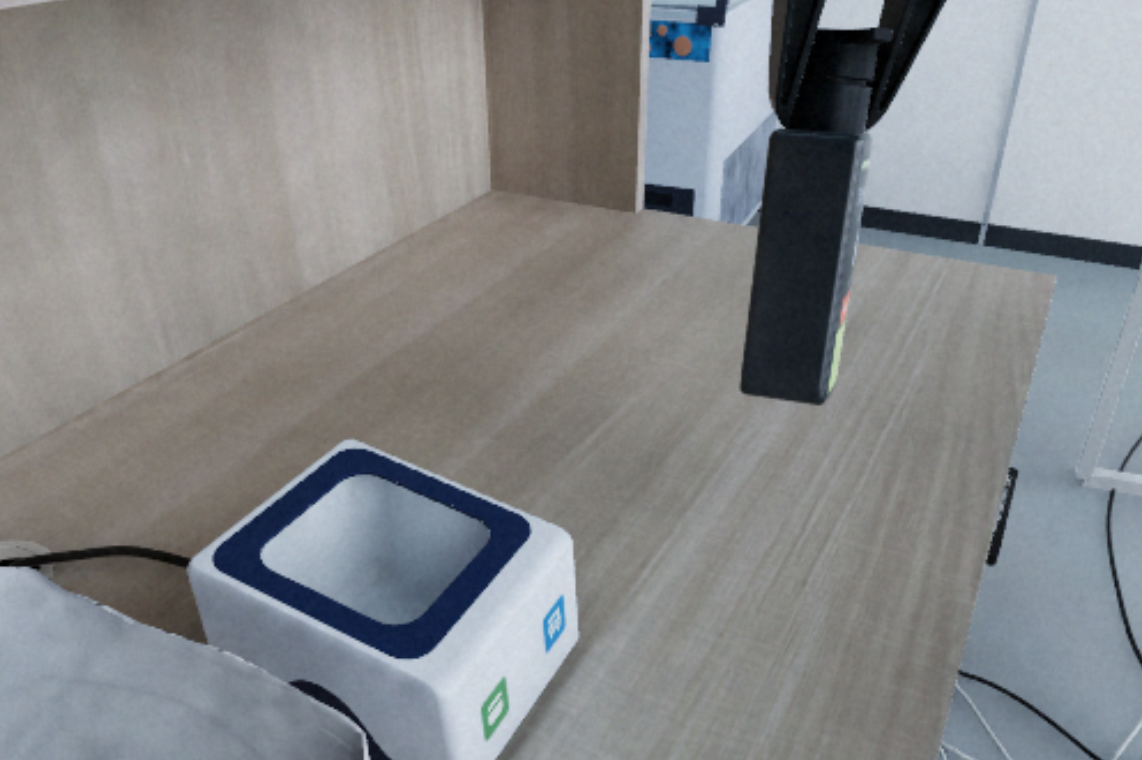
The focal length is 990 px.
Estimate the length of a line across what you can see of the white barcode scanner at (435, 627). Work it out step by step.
True size ≈ 12.6 cm
Edges: (260, 506), (536, 697)
Size in the image = sqrt((536 - 260)^2 + (697 - 506)^2) = 336 px
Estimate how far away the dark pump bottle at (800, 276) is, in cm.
36.4
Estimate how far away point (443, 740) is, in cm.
32.7
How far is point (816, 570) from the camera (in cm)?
45.2
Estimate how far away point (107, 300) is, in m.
0.568
